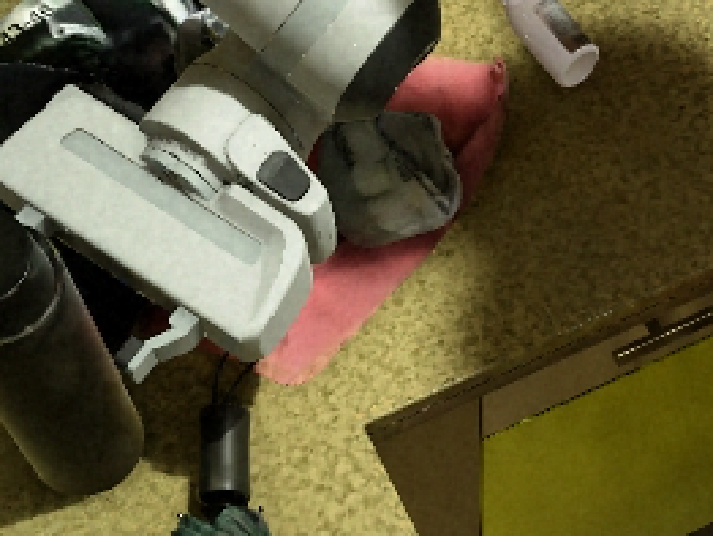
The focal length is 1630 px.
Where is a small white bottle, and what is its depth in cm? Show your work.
Location: (578, 50)
Endpoints: (530, 51), (571, 17)
Size in pixels = sqrt((571 - 530)^2 + (51 - 17)^2) = 53 px
Physical size ≈ 3.5 cm
Depth = focal length * physical size / size in pixels = 1630 * 3.5 / 53 = 107.6 cm
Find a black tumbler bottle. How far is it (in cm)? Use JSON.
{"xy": [31, 384], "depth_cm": 86.7}
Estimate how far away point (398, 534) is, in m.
1.00
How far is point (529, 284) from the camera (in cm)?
106.3
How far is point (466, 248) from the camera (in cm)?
107.7
